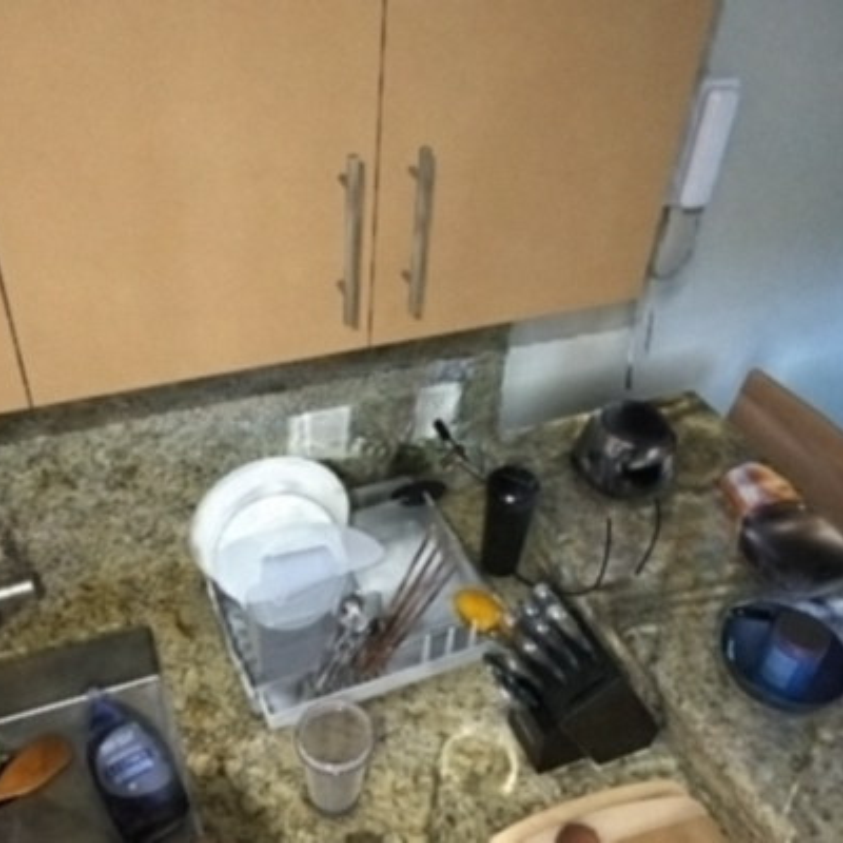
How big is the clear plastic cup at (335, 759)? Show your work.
Actual size ≈ 16.8 cm
Edge pixels: (335, 698), (335, 817)
Size in pixels = 817 - 698 = 119 px
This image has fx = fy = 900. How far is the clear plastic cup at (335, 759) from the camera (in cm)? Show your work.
Depth = focal length * actual size / size in pixels = 900 * 16.8 / 119 = 127.1 cm
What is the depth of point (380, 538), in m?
1.631
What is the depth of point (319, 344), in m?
1.065
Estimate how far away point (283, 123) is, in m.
0.887
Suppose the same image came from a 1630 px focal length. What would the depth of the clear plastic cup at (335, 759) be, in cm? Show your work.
Depth = focal length * actual size / size in pixels = 1630 * 16.8 / 119 = 230.1 cm
